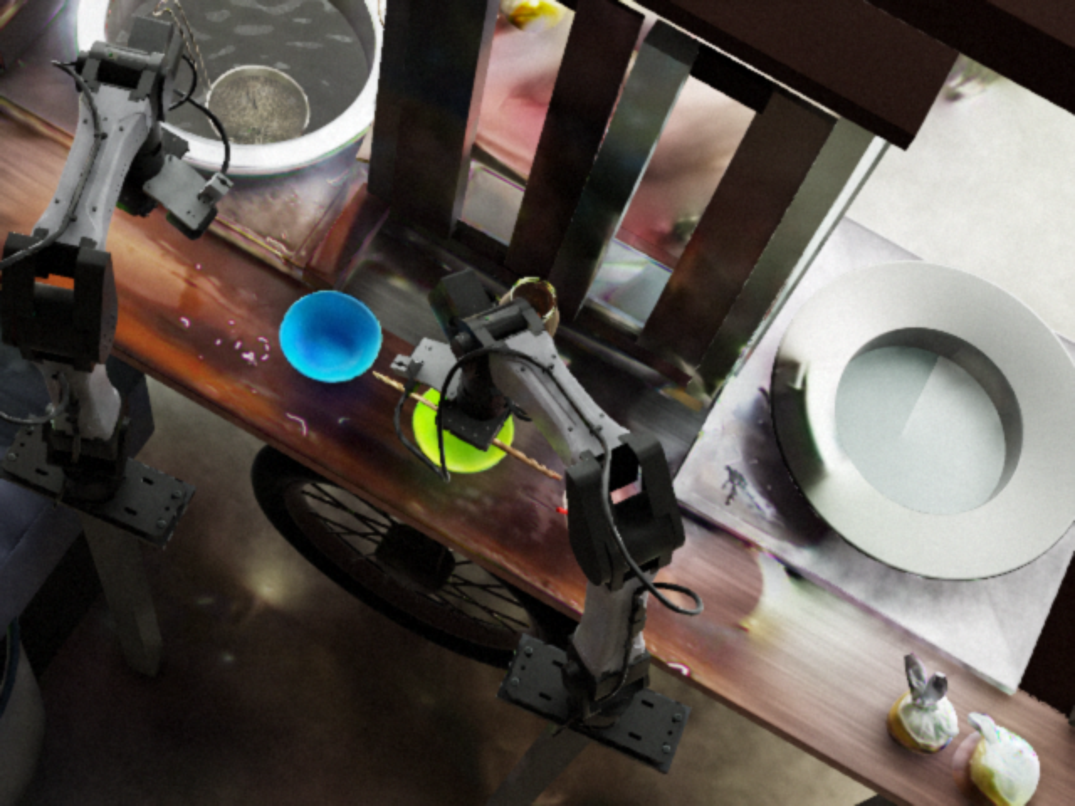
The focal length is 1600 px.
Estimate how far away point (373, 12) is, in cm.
212.7
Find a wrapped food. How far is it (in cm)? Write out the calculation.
Location: (922, 731)
Endpoints: (898, 698), (955, 714)
Size in the image = sqrt((955 - 898)^2 + (714 - 698)^2) = 59 px
Real size ≈ 6.5 cm
Distance from the camera = focal length * real size / size in the image = 1600 * 6.5 / 59 = 176.3 cm
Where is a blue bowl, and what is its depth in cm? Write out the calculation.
Location: (321, 345)
Endpoints: (278, 336), (381, 336)
Size in the image = 381 - 278 = 103 px
Real size ≈ 12.1 cm
Distance from the camera = focal length * real size / size in the image = 1600 * 12.1 / 103 = 188.0 cm
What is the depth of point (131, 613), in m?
2.252
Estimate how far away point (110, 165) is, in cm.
147.2
